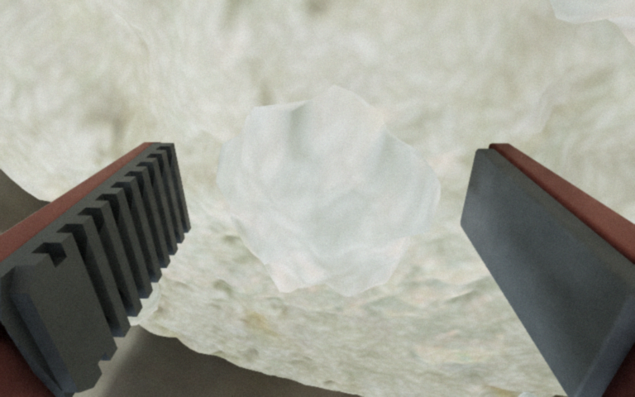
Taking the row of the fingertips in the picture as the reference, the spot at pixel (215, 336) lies below it.
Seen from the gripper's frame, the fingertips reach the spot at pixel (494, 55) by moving 32 mm right, 25 mm up and 6 mm forward.
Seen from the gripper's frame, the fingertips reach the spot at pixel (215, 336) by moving 53 mm left, 110 mm down and 54 mm forward.
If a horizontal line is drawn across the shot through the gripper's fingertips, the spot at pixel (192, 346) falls below it.
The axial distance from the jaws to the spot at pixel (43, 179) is 35 mm.
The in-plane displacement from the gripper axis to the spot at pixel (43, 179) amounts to 91 mm left and 16 mm down.
